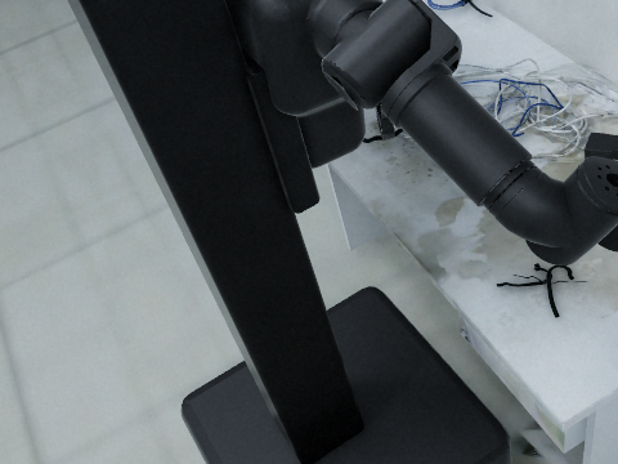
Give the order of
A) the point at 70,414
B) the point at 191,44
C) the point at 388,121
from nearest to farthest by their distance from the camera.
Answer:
the point at 191,44 → the point at 388,121 → the point at 70,414

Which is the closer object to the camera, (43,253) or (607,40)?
(607,40)

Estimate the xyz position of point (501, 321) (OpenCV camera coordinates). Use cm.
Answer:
(32.9, 15.3, 129.8)

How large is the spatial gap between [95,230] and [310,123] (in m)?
1.848

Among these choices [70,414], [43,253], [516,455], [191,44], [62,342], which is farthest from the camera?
[43,253]

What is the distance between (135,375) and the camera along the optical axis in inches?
90.72

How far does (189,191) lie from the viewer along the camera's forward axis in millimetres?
1098

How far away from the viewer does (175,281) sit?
2.531 m

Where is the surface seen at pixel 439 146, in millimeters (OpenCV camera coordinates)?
(149, -98, 867)

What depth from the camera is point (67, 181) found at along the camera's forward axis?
3024 mm

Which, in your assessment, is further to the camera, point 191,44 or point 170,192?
point 170,192

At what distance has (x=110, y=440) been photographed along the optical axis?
2.170m

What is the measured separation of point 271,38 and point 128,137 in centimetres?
227.3

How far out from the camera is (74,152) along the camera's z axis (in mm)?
3144

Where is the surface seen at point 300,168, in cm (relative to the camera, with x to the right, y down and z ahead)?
(-1.2, -9.5, 114.9)

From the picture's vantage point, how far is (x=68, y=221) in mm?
2858

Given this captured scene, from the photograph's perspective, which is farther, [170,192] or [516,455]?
[516,455]

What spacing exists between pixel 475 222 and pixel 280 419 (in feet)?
1.826

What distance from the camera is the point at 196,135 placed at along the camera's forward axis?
1.050 m

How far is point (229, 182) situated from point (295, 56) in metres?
0.226

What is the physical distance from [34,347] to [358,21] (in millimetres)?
1913

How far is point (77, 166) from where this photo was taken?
307.3cm

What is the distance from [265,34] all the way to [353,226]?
57.06 inches
